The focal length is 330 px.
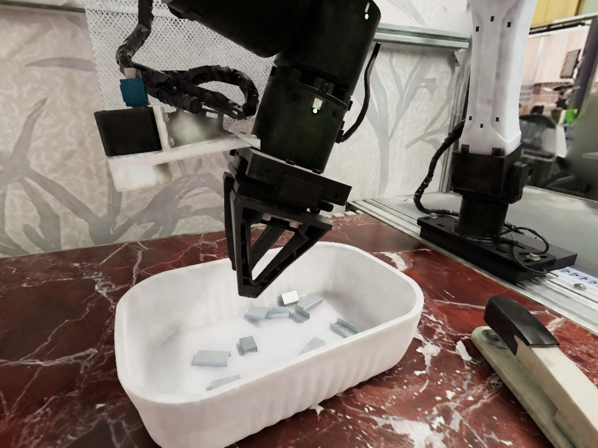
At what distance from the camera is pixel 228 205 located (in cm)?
25.1

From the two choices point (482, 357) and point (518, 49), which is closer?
point (482, 357)

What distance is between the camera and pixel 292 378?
212 millimetres

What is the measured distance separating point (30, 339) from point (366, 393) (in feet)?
1.054

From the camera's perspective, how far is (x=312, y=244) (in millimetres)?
222

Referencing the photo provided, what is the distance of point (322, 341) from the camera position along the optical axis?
0.311m

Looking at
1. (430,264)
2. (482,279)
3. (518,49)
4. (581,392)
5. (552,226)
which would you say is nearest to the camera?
(581,392)

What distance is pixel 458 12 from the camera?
2.409ft

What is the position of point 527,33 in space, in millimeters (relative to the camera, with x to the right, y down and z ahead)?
(262, -219, 378)

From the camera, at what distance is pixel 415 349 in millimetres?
316

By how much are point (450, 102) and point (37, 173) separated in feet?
2.844

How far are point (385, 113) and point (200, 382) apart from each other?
669 millimetres

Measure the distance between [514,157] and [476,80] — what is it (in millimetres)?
117

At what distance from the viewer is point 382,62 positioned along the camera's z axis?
2.307ft

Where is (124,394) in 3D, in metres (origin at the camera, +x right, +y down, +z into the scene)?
(-0.140, 0.136, 0.263)

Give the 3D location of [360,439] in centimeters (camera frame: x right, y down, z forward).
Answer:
(4.3, 15.1, 23.1)

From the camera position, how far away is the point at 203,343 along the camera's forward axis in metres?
0.315

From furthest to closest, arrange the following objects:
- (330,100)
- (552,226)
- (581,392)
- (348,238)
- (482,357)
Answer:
(552,226)
(348,238)
(482,357)
(581,392)
(330,100)

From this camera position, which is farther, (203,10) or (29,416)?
(29,416)

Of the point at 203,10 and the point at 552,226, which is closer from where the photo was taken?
the point at 203,10

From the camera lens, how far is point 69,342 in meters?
0.318

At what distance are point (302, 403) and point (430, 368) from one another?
13.0 centimetres

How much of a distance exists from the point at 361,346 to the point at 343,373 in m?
0.026
